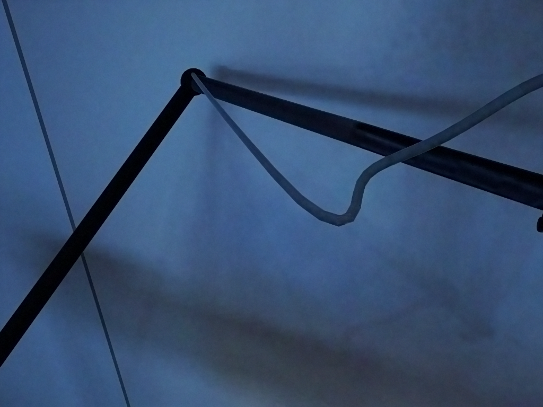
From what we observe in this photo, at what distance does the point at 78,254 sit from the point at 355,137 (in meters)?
0.37

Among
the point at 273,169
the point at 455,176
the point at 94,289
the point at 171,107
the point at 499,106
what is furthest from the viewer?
the point at 94,289

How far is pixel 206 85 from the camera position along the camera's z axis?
656 millimetres

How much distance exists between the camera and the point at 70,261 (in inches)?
23.63

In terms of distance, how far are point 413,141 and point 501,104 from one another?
177 millimetres

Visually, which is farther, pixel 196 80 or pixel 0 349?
pixel 196 80

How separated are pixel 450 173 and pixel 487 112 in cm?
14.9

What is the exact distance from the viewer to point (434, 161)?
39.3cm

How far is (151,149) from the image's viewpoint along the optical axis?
658 millimetres

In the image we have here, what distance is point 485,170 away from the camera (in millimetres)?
361

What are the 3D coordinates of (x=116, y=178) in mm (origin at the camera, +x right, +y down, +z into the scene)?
(-197, -31, 635)

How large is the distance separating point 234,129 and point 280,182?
131 millimetres

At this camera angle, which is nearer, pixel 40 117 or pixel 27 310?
pixel 27 310

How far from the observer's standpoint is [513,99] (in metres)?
0.24

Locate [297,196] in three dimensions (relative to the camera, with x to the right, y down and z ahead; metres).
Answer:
(0.015, -0.004, 0.290)

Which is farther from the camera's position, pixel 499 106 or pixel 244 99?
pixel 244 99

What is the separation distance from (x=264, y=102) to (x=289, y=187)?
0.28 meters

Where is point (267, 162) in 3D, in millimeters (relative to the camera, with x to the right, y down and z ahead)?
(-3, -28, 345)

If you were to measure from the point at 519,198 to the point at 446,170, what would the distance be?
5.9 centimetres

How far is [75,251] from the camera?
1.978 ft

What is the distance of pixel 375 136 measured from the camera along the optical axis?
43.9 cm

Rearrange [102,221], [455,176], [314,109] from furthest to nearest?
[102,221] > [314,109] > [455,176]

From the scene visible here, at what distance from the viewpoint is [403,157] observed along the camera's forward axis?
0.27 m
